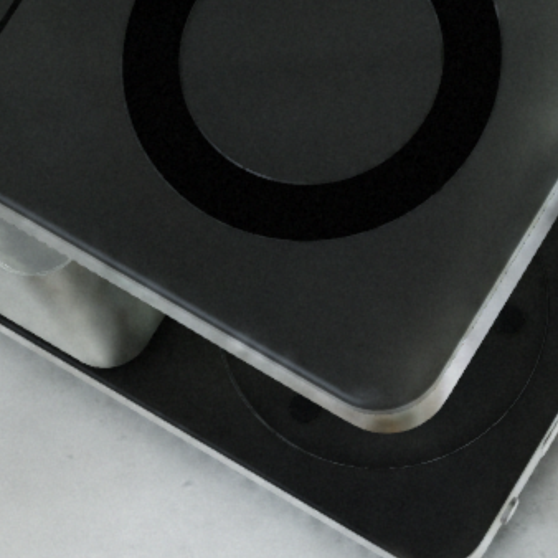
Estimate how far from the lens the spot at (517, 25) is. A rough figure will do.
Depth: 79 centimetres.

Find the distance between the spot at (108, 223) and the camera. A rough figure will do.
Depth: 79 centimetres.

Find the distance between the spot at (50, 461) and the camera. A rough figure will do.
Around 113 centimetres.

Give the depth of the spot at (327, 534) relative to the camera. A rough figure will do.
About 111 centimetres.

